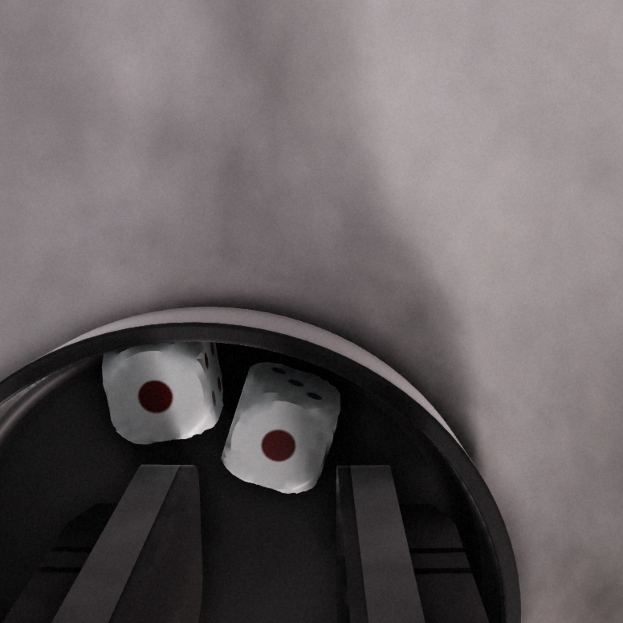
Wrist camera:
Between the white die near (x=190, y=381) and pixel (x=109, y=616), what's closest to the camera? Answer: pixel (x=109, y=616)
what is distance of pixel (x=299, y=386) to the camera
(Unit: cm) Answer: roughly 11 cm
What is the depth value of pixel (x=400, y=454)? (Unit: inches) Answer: roughly 5 in
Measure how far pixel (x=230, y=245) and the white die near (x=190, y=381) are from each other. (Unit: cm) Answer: roughly 2 cm
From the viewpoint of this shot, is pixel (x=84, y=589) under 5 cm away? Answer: nope
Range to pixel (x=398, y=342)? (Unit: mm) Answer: roughly 115 mm
